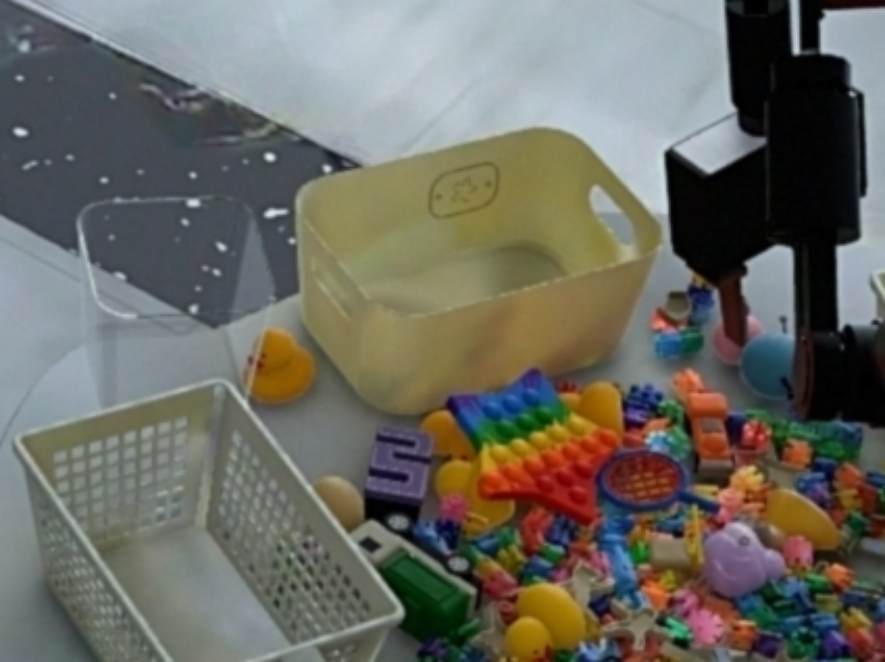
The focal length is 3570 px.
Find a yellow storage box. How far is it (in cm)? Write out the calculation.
Position in the image: (448, 250)
Edge pixels: (302, 311), (661, 224)
Apparent span = √((661 - 302)² + (311 - 224)²) = 369 px
Real span ≈ 26.0 cm
Distance from the camera = focal length × real span / apparent span = 3570 × 26.0 / 369 = 251.5 cm
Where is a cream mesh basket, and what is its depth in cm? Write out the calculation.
Position in the image: (196, 598)
Edge pixels: (93, 649), (318, 496)
Apparent span = √((318 - 93)² + (649 - 496)²) = 272 px
Real span ≈ 16.9 cm
Distance from the camera = focal length × real span / apparent span = 3570 × 16.9 / 272 = 221.8 cm
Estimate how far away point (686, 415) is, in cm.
248.2
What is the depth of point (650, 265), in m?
2.49
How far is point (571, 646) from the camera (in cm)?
228.3
